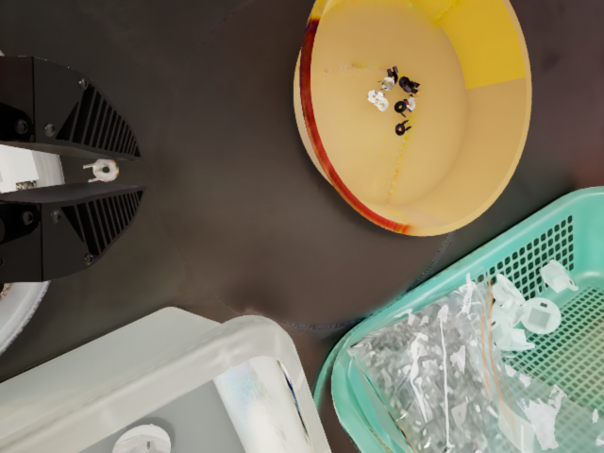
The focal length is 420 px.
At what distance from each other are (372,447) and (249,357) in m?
0.161

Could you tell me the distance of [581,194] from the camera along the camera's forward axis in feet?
1.421

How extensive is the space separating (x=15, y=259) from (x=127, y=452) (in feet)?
0.748

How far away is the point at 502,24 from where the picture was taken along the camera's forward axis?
0.321m

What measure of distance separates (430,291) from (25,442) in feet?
1.012

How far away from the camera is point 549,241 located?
42.9 cm

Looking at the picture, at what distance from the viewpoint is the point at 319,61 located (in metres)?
0.308

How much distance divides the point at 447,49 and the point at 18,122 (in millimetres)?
341

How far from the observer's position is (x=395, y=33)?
33.2 cm

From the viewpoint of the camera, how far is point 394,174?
0.350 m

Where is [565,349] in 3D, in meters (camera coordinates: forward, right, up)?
(0.417, 0.263, -0.123)

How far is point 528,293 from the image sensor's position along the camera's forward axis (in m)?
0.434

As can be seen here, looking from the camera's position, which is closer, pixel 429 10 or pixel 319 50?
pixel 319 50

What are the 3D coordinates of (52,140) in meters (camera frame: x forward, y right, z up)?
(0.118, -0.070, 0.024)

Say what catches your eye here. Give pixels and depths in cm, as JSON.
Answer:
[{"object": "round yellow tub", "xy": [462, 84], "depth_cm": 36.7}, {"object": "white housing", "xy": [508, 299], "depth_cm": 38.3}, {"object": "white clip", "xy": [107, 176], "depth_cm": 17.9}]

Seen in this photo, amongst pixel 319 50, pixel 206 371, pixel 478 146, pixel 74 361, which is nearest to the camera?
pixel 206 371

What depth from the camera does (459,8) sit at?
0.328m

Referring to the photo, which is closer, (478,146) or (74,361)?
(74,361)
